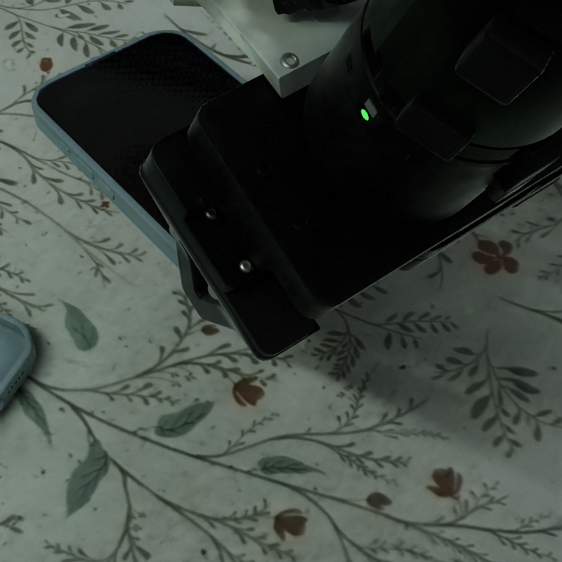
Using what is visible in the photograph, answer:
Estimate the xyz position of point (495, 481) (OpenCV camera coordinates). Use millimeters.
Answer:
(76, 71, 439)

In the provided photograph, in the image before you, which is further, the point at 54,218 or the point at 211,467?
the point at 54,218

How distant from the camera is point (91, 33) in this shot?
0.591 metres

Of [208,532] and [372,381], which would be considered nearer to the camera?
[208,532]

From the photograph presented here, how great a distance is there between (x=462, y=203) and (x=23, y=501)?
20.5 centimetres

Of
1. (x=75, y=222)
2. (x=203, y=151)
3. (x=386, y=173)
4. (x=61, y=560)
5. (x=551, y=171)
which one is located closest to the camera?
(x=386, y=173)

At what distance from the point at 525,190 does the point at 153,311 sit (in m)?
0.177

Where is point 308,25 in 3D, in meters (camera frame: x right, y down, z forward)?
(0.008, -0.071, 0.347)

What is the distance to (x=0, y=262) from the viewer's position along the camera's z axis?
1.671 ft

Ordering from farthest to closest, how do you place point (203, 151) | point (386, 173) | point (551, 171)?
point (551, 171), point (203, 151), point (386, 173)

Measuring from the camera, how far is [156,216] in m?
0.442

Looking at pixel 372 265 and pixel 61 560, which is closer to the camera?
pixel 372 265

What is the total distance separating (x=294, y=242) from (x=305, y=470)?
140 mm

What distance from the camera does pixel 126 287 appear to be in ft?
1.636

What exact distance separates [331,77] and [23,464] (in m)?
0.208

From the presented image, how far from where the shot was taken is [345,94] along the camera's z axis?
31.1cm

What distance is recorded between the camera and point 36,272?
0.505 metres

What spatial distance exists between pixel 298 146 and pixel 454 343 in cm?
16.2

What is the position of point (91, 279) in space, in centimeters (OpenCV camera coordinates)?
(-7.7, -0.1, 50.2)

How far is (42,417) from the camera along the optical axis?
0.464 metres

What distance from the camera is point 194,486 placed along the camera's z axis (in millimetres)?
444

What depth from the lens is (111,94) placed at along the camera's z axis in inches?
19.20

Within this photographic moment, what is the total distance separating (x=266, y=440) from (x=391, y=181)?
16.3cm
